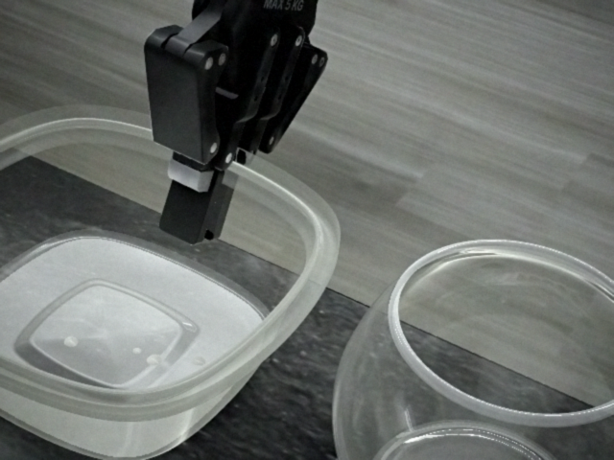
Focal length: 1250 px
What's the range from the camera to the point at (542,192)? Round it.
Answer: Roughly 7 ft.
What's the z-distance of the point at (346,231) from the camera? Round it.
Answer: Roughly 7 ft.
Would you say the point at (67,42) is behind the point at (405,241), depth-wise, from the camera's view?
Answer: Yep.
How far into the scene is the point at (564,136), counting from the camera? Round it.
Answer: Roughly 8 ft.
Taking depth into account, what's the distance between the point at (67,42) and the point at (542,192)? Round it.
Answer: Roughly 3 ft.
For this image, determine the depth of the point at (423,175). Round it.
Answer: Roughly 7 ft.
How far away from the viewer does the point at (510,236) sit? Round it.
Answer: Roughly 7 ft.
